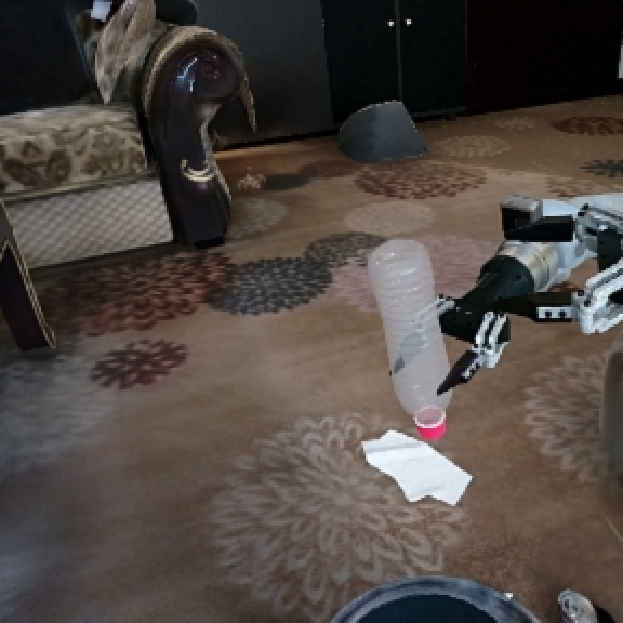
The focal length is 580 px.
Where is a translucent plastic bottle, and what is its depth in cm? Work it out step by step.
Pixel: (418, 388)
Opposite edges: (385, 339), (441, 327)
Span in the image = √((441 - 385)² + (339 - 327)²) = 57 px
Real span ≈ 5.4 cm
Distance from the camera = focal length · real span / span in the image = 580 · 5.4 / 57 = 54.9 cm
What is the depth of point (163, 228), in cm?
191.8
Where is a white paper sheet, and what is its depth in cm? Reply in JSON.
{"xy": [396, 455], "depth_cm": 109.2}
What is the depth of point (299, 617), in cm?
82.9
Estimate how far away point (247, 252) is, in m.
1.98
